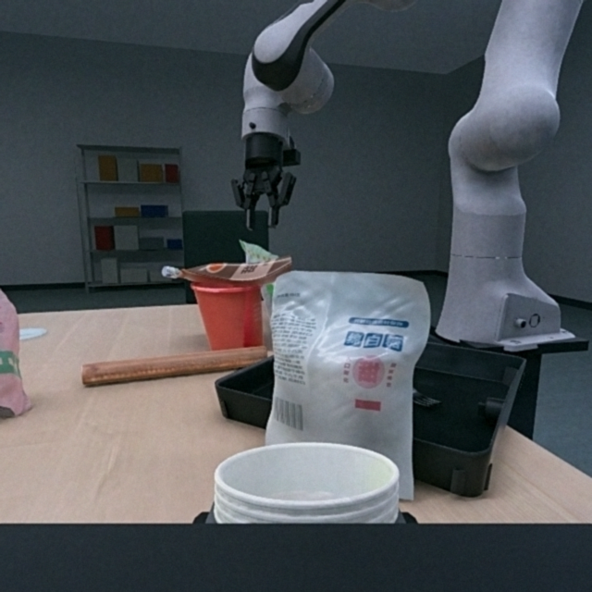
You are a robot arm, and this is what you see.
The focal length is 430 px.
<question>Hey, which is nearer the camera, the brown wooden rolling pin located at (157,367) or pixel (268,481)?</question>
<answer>pixel (268,481)</answer>
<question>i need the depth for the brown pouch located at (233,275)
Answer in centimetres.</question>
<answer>66.7</answer>
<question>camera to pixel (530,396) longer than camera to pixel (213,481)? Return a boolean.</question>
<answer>true</answer>
